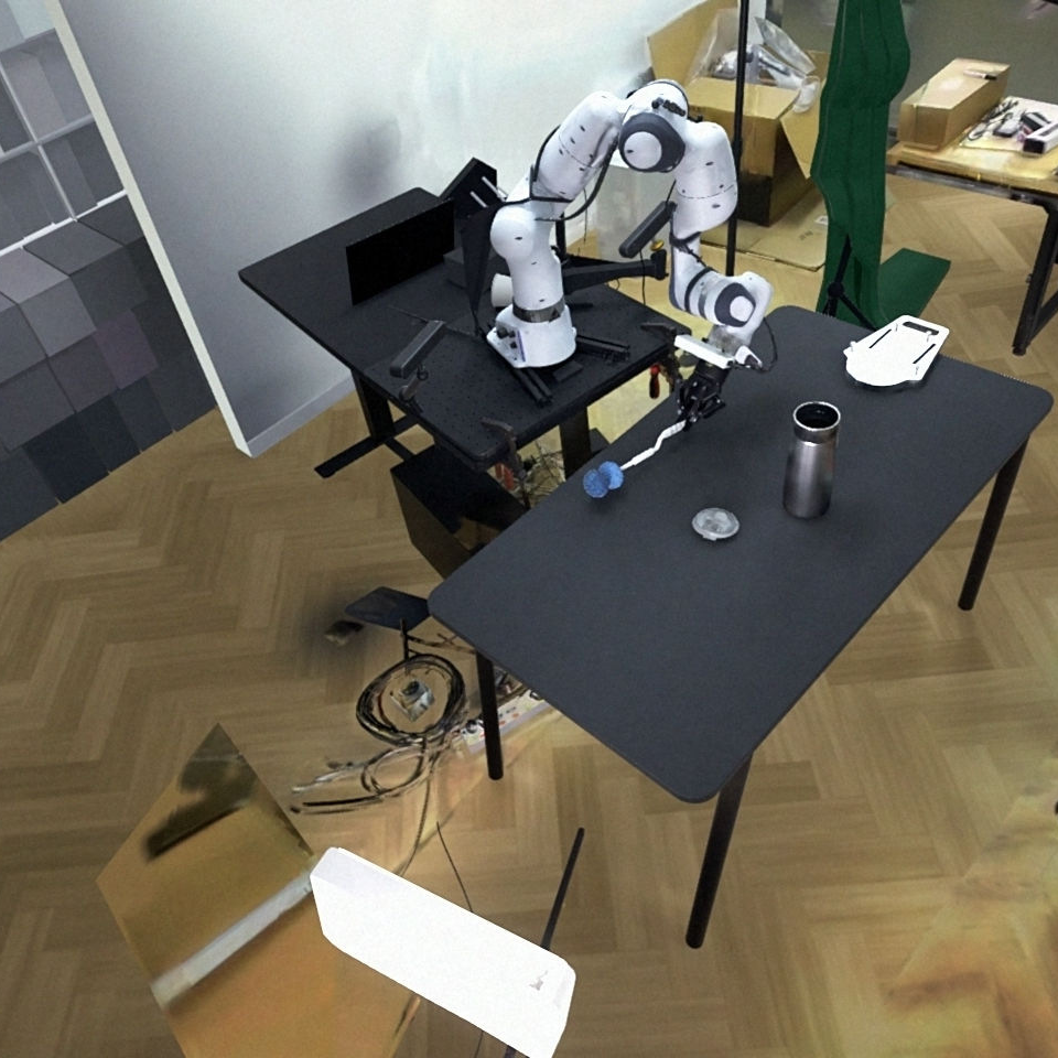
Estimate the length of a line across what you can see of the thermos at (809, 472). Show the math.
Physical span: about 23.9 cm
Edge pixels: (803, 519), (818, 402)
Span in pixels = sqrt((818 - 803)^2 + (519 - 402)^2) = 118 px
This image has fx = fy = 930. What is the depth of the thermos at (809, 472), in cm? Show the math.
Depth = focal length * physical span / span in pixels = 930 * 23.9 / 118 = 188.4 cm
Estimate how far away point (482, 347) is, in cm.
229.5
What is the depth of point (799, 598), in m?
1.739
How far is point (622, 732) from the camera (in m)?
1.597
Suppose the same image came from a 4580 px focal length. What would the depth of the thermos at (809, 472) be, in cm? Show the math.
Depth = focal length * physical span / span in pixels = 4580 * 23.9 / 118 = 927.6 cm
